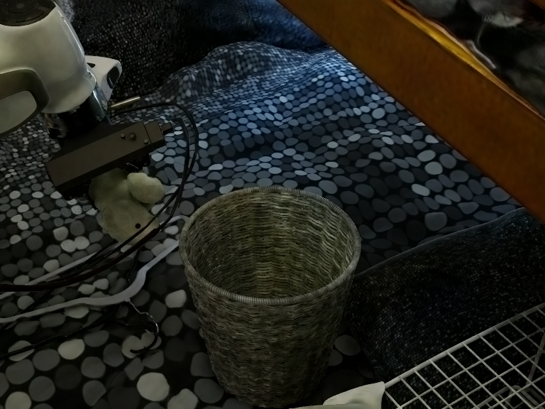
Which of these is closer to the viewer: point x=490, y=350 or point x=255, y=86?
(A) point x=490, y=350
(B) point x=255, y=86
A
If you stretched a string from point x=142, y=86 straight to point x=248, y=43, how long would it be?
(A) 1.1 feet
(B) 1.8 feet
A
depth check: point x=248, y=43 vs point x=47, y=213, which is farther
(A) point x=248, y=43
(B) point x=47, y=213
A
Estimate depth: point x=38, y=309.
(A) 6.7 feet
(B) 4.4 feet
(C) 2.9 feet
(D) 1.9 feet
B
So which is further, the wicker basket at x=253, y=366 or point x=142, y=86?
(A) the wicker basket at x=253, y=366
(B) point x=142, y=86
B
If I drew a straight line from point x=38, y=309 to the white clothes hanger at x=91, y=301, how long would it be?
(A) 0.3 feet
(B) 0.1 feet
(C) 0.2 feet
A
